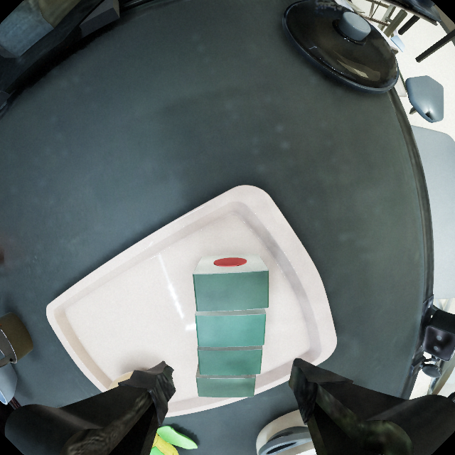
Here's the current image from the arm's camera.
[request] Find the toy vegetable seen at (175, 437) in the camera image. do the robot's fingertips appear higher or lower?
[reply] higher
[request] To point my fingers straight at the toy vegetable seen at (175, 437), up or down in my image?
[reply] down
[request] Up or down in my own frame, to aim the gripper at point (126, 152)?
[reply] up
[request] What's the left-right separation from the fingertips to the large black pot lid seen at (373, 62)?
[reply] 11.9cm right
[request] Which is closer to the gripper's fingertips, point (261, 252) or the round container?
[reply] point (261, 252)
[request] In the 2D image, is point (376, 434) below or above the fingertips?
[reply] below
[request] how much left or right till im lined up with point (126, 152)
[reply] 7.3cm left
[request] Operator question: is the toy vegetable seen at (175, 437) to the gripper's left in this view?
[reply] yes
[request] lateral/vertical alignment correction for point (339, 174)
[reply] 7.6cm right, 11.1cm up
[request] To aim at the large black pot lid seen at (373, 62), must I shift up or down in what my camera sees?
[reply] up
